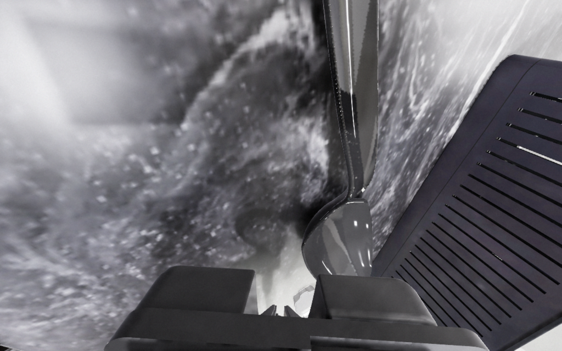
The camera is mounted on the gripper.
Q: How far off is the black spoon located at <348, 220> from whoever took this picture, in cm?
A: around 16.4 cm
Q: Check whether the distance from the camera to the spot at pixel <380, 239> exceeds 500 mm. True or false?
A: false
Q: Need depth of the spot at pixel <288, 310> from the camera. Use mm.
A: around 123 mm
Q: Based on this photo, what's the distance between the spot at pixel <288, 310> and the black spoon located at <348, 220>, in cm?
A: around 7.2 cm
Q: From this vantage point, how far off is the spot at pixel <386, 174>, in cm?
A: around 16.5 cm
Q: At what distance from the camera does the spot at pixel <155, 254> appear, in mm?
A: around 107 mm
